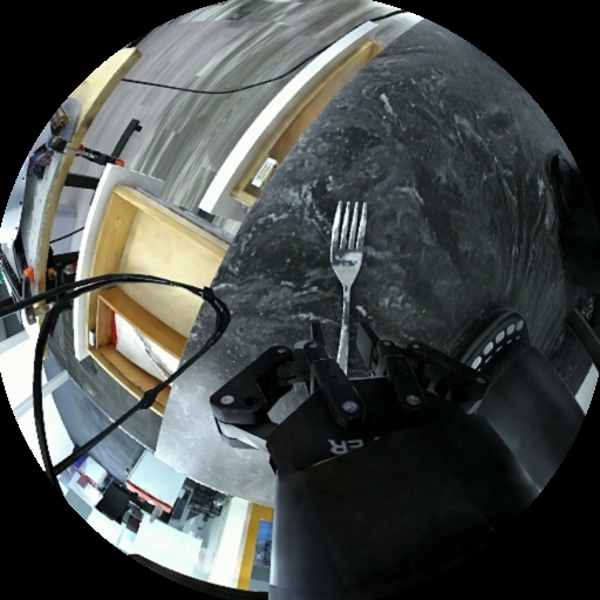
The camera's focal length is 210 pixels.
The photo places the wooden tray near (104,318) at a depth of 324 millimeters.
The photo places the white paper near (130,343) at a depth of 365 millimeters.
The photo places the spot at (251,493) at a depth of 292 millimeters.
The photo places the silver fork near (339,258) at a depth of 172 millimeters.
